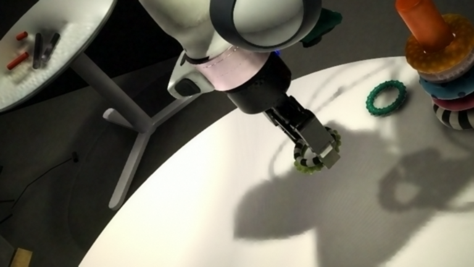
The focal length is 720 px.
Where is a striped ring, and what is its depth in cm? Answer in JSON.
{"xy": [313, 162], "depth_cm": 88.4}
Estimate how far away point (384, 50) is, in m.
2.798
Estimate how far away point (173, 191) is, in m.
1.220
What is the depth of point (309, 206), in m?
1.004
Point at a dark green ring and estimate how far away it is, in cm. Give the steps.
Position in the image: (371, 109)
Edge pixels: (368, 109), (404, 85)
Apparent size = √((404 - 368)² + (109 - 85)²) = 43 px
Real size ≈ 6.0 cm
Distance from the camera = focal length × real size / apparent size = 720 × 6.0 / 43 = 100.5 cm
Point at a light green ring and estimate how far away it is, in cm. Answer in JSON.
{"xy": [318, 169], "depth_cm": 88.4}
